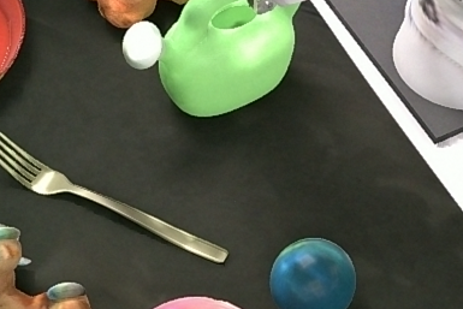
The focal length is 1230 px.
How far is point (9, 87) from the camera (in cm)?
103.1
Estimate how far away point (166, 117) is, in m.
1.031
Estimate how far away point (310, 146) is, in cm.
103.0
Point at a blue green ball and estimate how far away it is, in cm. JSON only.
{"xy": [331, 279], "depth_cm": 87.8}
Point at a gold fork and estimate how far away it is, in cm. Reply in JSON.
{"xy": [42, 183], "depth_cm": 96.7}
